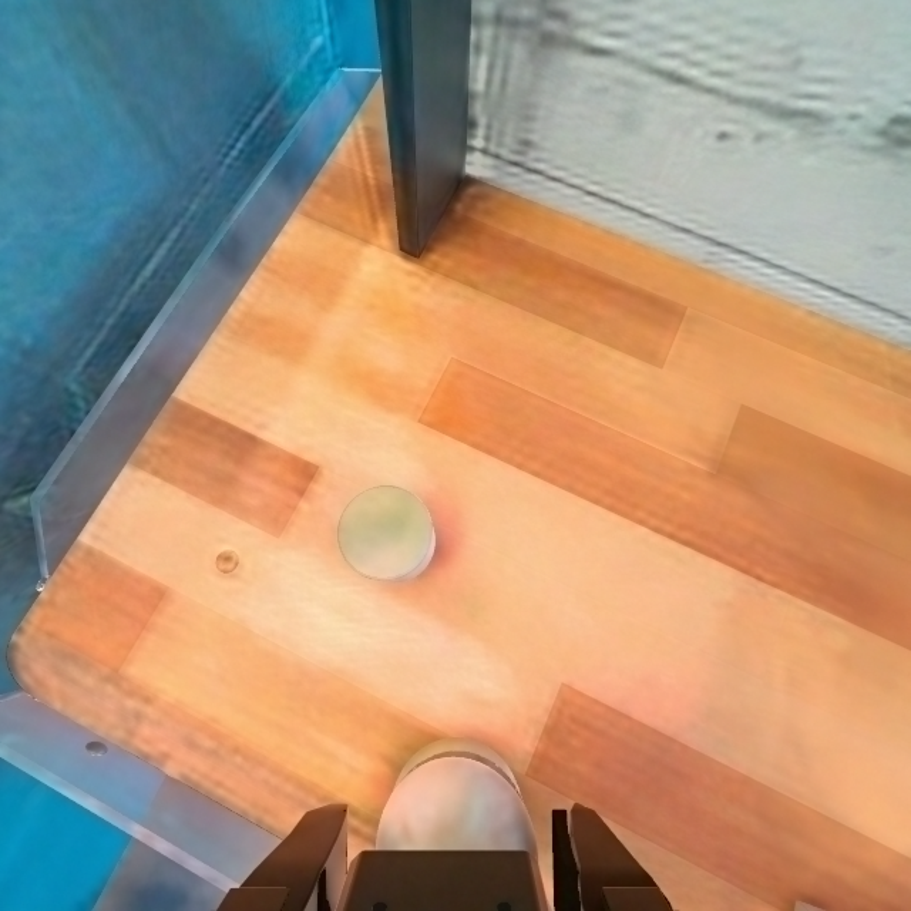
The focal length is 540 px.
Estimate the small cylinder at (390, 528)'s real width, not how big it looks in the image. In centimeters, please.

2.9

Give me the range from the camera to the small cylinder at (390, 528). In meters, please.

0.159

